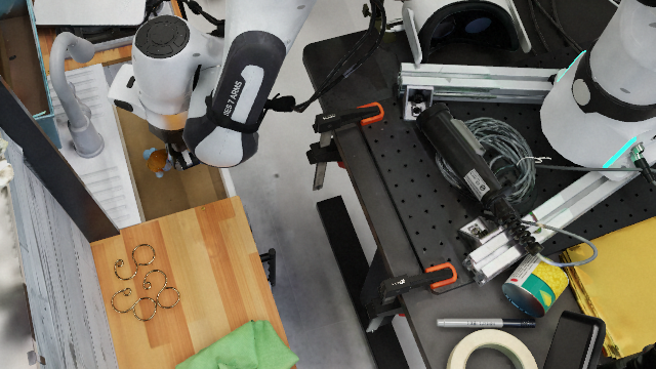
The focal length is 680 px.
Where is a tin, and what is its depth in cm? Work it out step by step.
Location: (528, 280)
Opposite edges: (516, 269), (555, 301)
Span in the image = sqrt((555 - 516)^2 + (301 - 269)^2) = 50 px
Physical span ≈ 6.3 cm
Distance = focal length * physical span / span in the image = 680 * 6.3 / 50 = 85.7 cm
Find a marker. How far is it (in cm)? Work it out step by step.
Location: (463, 322)
Opposite edges: (435, 323), (536, 323)
Span in the image = 536 - 435 = 101 px
Physical span ≈ 13.4 cm
Distance = focal length * physical span / span in the image = 680 * 13.4 / 101 = 90.2 cm
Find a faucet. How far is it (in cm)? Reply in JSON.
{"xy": [71, 107], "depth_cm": 103.2}
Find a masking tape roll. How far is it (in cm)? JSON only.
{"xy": [514, 344], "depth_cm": 87.5}
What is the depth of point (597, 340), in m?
0.588
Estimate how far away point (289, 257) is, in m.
1.695
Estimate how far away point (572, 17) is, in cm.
114.3
